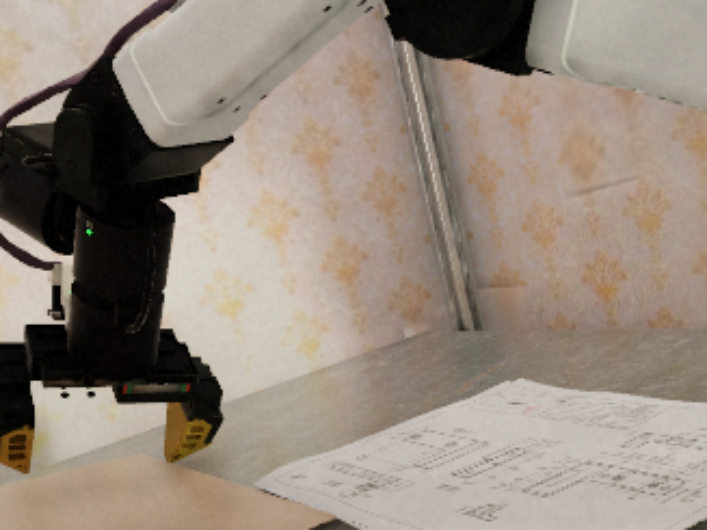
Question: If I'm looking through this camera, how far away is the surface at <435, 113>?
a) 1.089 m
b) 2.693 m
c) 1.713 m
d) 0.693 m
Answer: a

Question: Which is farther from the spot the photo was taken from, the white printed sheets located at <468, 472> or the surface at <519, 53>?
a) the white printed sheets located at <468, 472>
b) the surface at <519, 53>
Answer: a

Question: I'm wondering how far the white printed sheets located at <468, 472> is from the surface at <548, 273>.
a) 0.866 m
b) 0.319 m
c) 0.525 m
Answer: c

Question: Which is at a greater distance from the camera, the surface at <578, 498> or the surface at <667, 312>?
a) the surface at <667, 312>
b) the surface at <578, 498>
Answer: a

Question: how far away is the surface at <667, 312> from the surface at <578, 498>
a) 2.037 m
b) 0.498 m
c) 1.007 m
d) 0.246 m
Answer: b

